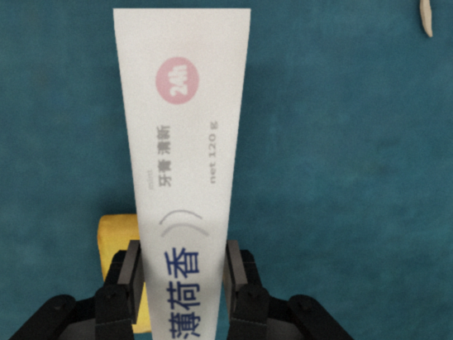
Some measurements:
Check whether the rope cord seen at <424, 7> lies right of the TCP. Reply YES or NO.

YES.

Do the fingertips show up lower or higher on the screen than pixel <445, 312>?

Higher.

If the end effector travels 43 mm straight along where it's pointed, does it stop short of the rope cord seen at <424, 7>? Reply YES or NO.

YES.

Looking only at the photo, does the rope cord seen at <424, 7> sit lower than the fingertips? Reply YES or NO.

NO.

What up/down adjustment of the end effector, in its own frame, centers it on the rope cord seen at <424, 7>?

Up by 117 mm.

